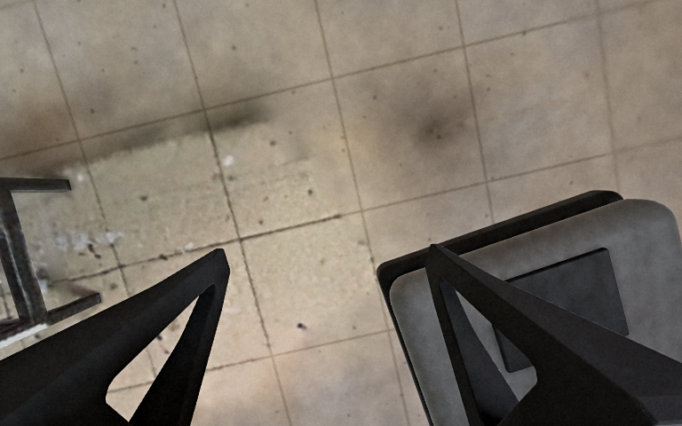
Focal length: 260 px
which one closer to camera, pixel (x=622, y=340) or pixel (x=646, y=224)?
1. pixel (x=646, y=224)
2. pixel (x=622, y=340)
2.
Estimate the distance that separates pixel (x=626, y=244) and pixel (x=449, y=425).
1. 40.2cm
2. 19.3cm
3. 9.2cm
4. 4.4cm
1.
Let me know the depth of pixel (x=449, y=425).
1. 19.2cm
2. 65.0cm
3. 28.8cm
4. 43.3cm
4.
